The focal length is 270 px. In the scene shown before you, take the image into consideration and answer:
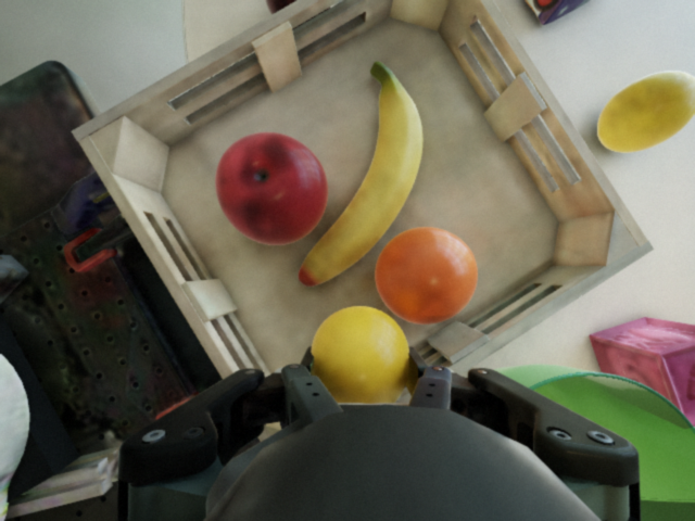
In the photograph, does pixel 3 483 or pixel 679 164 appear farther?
pixel 679 164

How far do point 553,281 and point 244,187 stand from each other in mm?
234

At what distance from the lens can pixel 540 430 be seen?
0.260ft

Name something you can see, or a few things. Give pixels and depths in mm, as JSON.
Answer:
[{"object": "yellow lemon", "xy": [667, 109], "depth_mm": 199}, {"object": "orange fruit", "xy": [411, 271], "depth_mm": 169}, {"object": "yellow banana", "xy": [402, 114], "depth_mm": 205}, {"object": "red apple", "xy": [285, 197], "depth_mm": 162}]

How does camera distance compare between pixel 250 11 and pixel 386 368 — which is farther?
pixel 250 11

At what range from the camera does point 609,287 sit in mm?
244

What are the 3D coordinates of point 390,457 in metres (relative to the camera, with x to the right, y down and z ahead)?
(0.005, 0.025, 0.034)

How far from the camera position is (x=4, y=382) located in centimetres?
21.4

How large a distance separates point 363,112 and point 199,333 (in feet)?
0.723

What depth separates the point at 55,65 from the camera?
11.22 inches

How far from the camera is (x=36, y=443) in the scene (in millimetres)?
220

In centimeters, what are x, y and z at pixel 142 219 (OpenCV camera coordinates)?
(-14.1, -2.8, 18.8)

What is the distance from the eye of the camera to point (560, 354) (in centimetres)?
24.2

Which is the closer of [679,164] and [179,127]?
[179,127]

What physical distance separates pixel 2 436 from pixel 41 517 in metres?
0.118

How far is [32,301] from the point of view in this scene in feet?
0.859

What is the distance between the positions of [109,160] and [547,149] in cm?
32.0

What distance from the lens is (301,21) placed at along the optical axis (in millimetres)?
198
